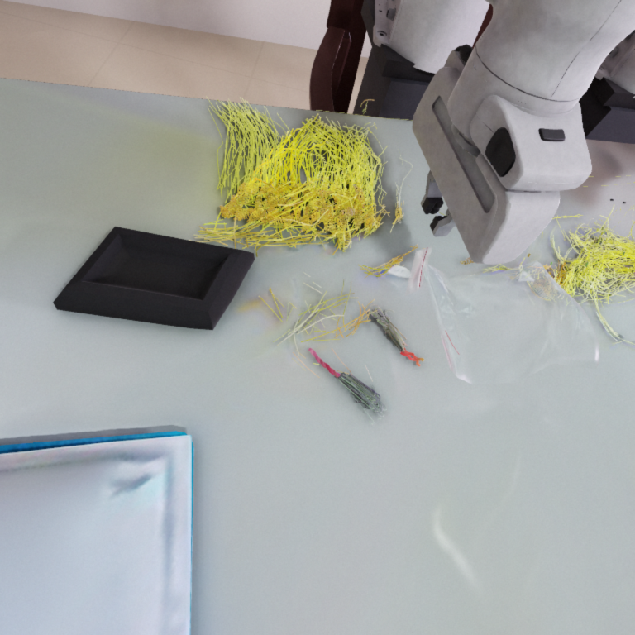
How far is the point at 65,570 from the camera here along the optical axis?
9.24 inches

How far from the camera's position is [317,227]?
444mm

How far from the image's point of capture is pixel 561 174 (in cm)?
26.5

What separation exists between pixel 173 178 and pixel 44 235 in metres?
0.15

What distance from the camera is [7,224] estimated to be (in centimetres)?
37.0

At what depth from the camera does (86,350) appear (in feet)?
1.08

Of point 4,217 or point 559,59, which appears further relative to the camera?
point 4,217

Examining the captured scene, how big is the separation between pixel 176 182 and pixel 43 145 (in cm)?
15.1

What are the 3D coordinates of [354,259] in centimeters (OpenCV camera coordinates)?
(4.2, -6.7, 43.2)

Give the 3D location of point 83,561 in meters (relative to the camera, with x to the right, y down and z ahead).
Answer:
(-0.149, 0.156, 0.238)

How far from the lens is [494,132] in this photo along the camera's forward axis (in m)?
0.28

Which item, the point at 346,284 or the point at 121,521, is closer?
the point at 121,521

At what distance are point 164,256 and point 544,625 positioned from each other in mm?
450

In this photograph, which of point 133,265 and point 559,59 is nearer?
point 559,59

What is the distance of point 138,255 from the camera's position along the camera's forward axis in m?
0.36

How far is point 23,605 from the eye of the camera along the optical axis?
0.734 ft

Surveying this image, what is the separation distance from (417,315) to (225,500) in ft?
0.86
